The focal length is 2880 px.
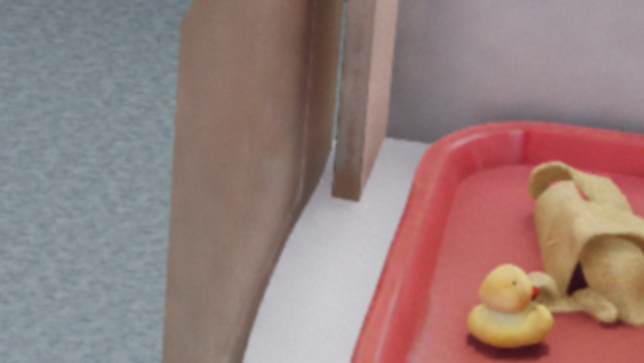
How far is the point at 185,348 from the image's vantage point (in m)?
1.05

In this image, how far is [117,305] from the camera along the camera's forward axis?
2757 millimetres

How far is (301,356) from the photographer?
1.16 metres

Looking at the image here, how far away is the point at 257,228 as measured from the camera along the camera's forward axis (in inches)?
46.74

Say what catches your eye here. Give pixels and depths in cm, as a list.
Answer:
- yellow rubber duck [501,323]: 115.4 cm
- yellow cloth [571,224]: 119.9 cm

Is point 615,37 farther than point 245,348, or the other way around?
point 615,37

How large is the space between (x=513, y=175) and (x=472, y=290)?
0.389 ft

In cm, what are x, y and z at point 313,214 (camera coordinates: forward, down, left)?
(127.6, 1.5, 0.4)

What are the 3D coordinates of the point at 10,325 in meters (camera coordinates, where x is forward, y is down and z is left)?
(2.706, 0.135, 0.293)

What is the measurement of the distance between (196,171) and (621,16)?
0.35m

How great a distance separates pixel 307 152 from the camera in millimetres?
1307

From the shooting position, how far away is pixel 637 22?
131.6cm

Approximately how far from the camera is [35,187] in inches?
117.26

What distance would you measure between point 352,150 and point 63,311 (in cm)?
148.6

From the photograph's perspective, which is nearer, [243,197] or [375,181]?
[243,197]

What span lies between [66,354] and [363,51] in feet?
4.74

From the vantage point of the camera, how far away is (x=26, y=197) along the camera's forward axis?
295.6 cm
